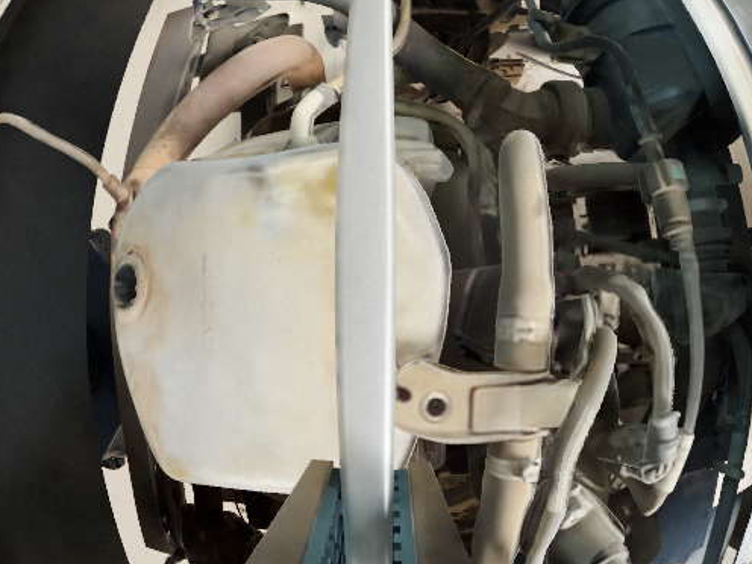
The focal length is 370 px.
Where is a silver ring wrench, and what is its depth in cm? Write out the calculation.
Position in the image: (357, 391)
Edge pixels: (335, 275), (395, 276)
Apparent size = sqrt((395 - 335)^2 + (276 - 275)^2) = 60 px
Real size: about 1.0 cm
Distance = focal length * real size / apparent size = 370 * 1.0 / 60 = 6.2 cm
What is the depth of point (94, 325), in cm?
62.7
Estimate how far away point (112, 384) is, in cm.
61.3
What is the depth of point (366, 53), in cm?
6.4
